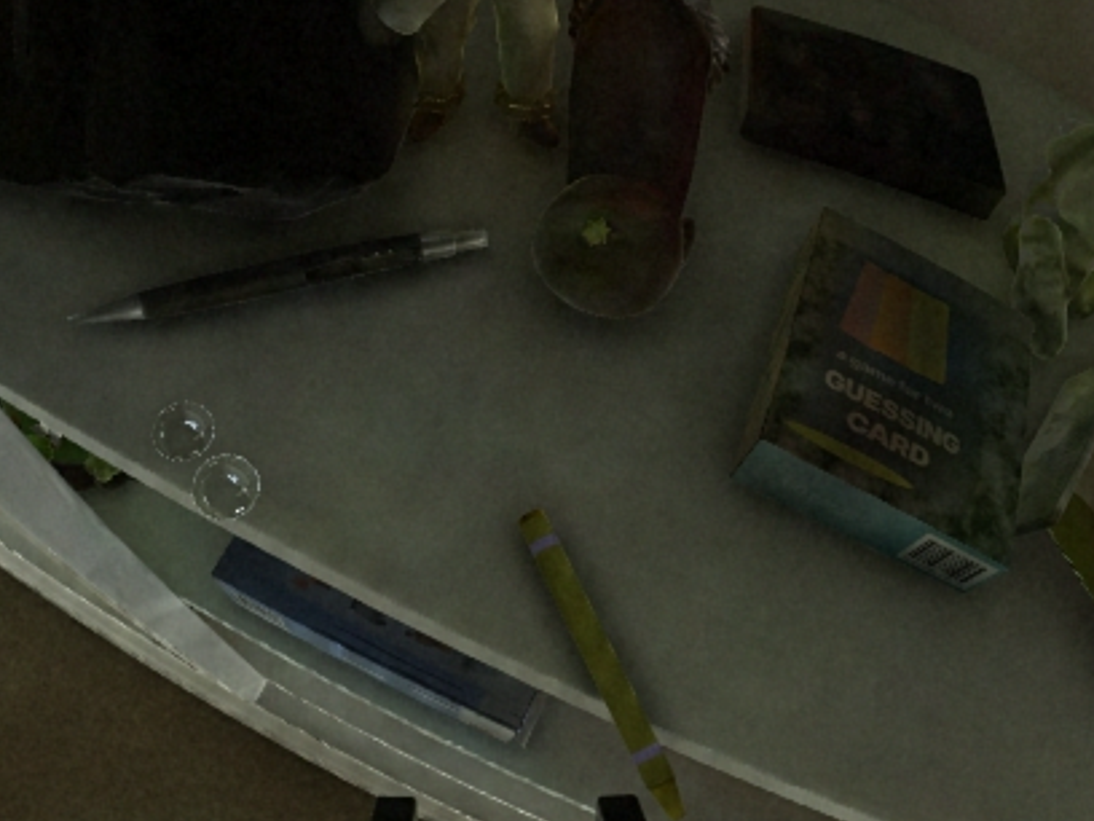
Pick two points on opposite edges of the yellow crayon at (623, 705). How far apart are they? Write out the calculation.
True size: about 9.1 cm
Edge pixels: (527, 512), (679, 818)
Apparent size = sqrt((679 - 527)^2 + (818 - 512)^2) = 342 px
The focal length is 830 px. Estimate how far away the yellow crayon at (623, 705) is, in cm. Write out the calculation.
Distance from the camera = focal length * true size / apparent size = 830 * 9.1 / 342 = 22.1 cm
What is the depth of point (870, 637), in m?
0.222
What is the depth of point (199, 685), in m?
0.787
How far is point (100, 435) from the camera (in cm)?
23.5
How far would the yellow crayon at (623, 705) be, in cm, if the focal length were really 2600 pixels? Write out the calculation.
Distance from the camera = focal length * true size / apparent size = 2600 * 9.1 / 342 = 69.2 cm
